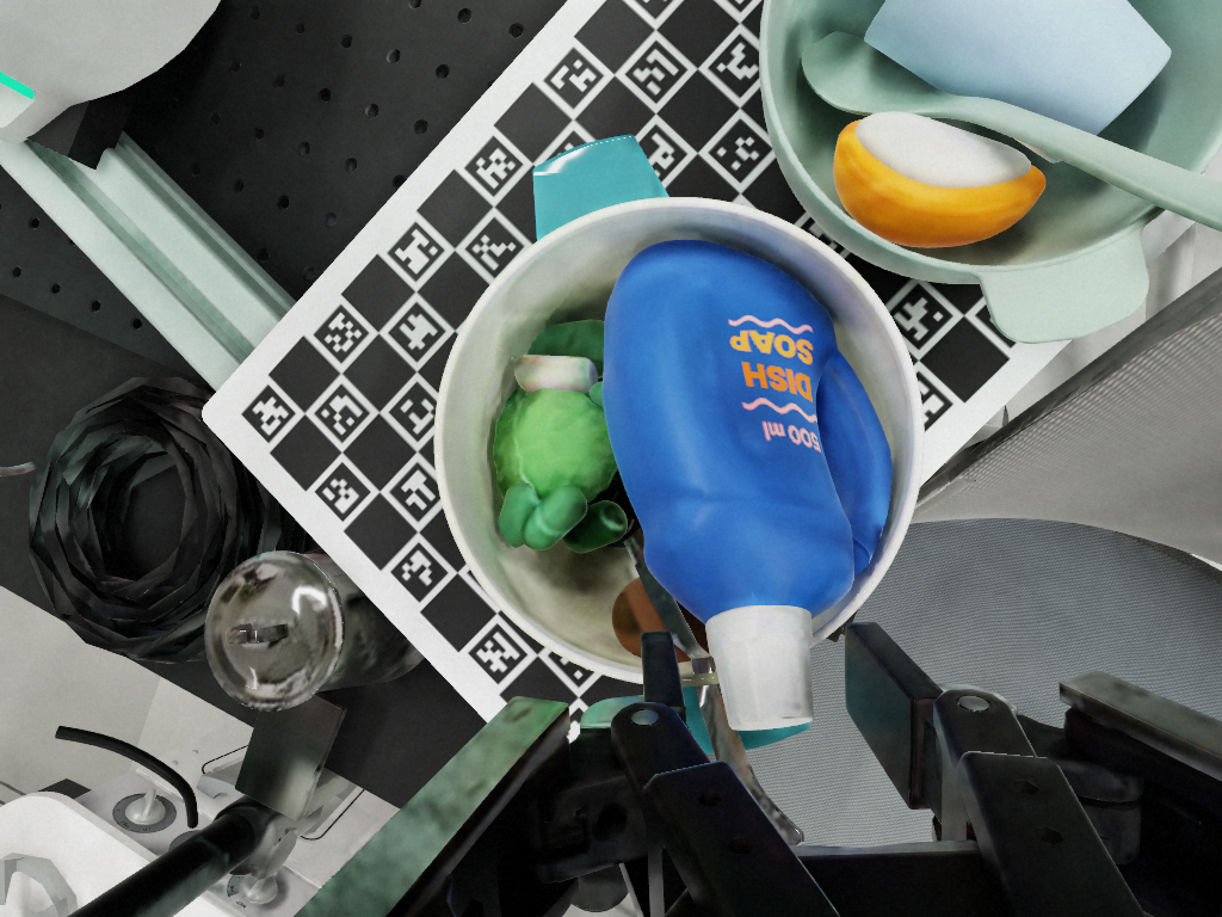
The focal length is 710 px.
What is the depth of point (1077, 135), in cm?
18.1
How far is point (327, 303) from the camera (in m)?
0.255
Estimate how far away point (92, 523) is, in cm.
32.9
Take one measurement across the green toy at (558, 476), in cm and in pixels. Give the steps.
Real size ~ 5.0 cm
Edges: (552, 389), (564, 543)
Size in pixels = sqrt((564 - 552)**2 + (543 - 389)**2) = 154 px
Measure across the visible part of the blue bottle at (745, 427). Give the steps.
Real size ~ 7.2 cm
Edges: (617, 465), (866, 392)
Size in pixels = sqrt((866 - 617)**2 + (465 - 392)**2) = 259 px
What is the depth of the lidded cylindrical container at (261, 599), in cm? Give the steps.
Real size ~ 5.5 cm
Edges: (274, 551), (274, 711)
Size in pixels = 711 - 551 = 160 px
Depth = focal length * real size / size in pixels = 710 * 5.5 / 160 = 24.4 cm
